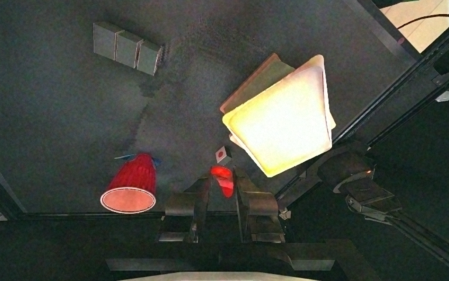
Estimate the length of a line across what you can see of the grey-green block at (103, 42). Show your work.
Physical span: about 4.5 cm
Opposite edges: (100, 54), (110, 23)
Span in the image = sqrt((110 - 100)^2 + (54 - 23)^2) = 33 px
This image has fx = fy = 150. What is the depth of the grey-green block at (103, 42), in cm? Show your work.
Distance from the camera = focal length * physical span / span in the image = 150 * 4.5 / 33 = 20.5 cm
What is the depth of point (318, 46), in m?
0.282
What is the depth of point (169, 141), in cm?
36.1
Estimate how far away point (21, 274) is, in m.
0.364
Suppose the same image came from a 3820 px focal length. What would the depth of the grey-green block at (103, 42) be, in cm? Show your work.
Distance from the camera = focal length * physical span / span in the image = 3820 * 4.5 / 33 = 520.9 cm
